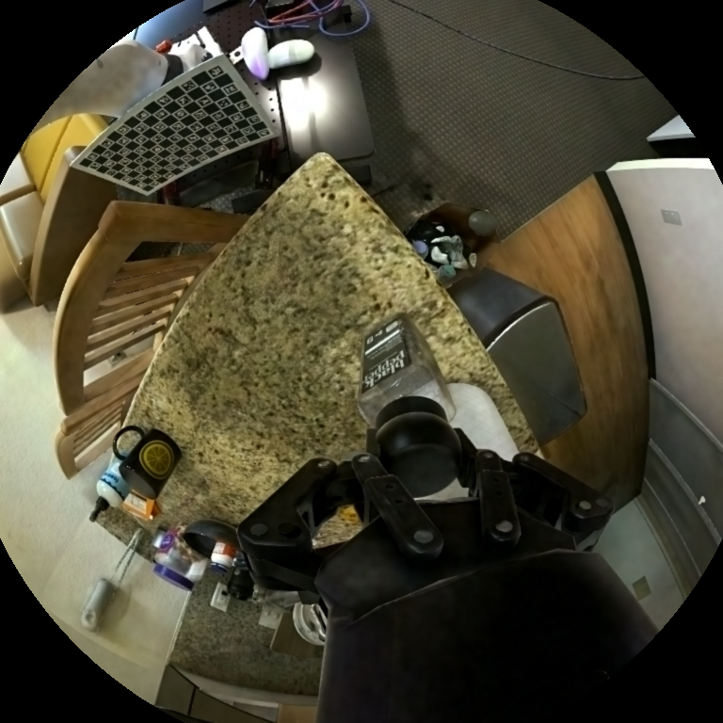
[request] How far apart, point to point, are the clear jar located at (174,542) and the wooden chair located at (79,299)?
[reply] 23.3 inches
[request] Which is closer to the camera if you compare the clear jar located at (174,542) and the black mug located at (140,462)?
[reply] The black mug
[request] Of the calibration board located at (213,90) and the wooden chair located at (79,299), which one is farther from the camera?
[reply] The wooden chair
[request] Judging from the image, how far is the calibration board located at (213,90) from the black mug located at (140,462)?
[reply] 21.2 inches
[request] The spot at pixel (291,393) is how far from the camera?
[reply] 13.0 inches
[request] What depth does the camera see the spot at pixel (343,74) at?
[reply] 12.0 inches
[request] dist the spot at pixel (522,419) to the spot at pixel (259,445)?
[reply] 14.9 inches
